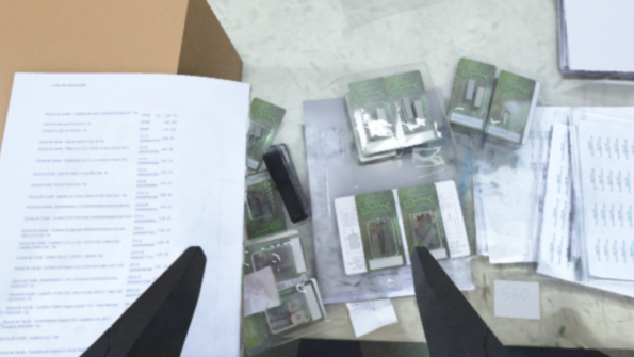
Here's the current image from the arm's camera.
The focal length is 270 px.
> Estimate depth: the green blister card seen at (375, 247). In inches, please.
It's roughly 14.1in from the lens.
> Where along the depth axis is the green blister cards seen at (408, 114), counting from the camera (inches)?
The green blister cards seen at (408, 114) sits about 14.4in away.
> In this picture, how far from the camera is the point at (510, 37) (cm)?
41.4cm.
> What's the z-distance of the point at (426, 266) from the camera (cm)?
That's 9.8cm.
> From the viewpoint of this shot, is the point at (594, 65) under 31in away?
yep
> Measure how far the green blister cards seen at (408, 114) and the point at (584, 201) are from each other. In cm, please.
Best guess: 27.0cm.
